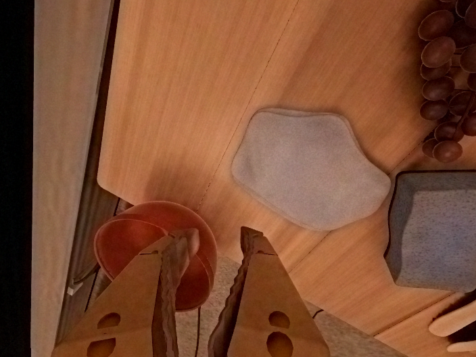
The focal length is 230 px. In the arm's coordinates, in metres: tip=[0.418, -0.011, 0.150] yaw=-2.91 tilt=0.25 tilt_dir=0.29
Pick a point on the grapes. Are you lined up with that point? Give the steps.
Grapes: at (468, 31)
Going straight down, the gripper lands at: (248, 168)
Gap right in the picture ≈ 0.139 m
Gap up in the picture ≈ 0.118 m
Picture right, in the arm's axes = (cos(yaw), sin(yaw)) = (cos(-2.91), sin(-2.91)) = (-0.973, -0.230)
Picture up, in the arm's axes = (-sin(yaw), cos(yaw)) = (0.230, -0.973)
Move = gap right × picture right + gap up × picture up = 0.139 × (-0.973, -0.230) + 0.118 × (0.230, -0.973) = (-0.108, -0.147) m
New position = tip + move = (0.418, -0.011) + (-0.108, -0.147) = (0.310, -0.158) m
Length of the move = √((-0.108)² + (-0.147)²) = 0.182 m
Lined up (within 0.02 m)? 0.182 ≥ 0.02, so no
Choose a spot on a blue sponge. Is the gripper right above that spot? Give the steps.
Blue sponge: at (436, 251)
Going straight down, the gripper lands at: (248, 168)
Gap right in the picture ≈ 0.175 m
Gap up in the picture ≈ -0.045 m
Picture right, in the arm's axes = (cos(yaw), sin(yaw)) = (cos(-2.91), sin(-2.91)) = (-0.973, -0.230)
Picture up, in the arm's axes = (-sin(yaw), cos(yaw)) = (0.230, -0.973)
Move = gap right × picture right + gap up × picture up = 0.175 × (-0.973, -0.230) + (-0.045) × (0.230, -0.973) = (-0.181, 0.004) m
New position = tip + move = (0.418, -0.011) + (-0.181, 0.004) = (0.237, -0.007) m
Length of the move = √((-0.181)² + 0.004²) = 0.181 m
Lined up (within 0.02 m)? 0.181 ≥ 0.02, so no
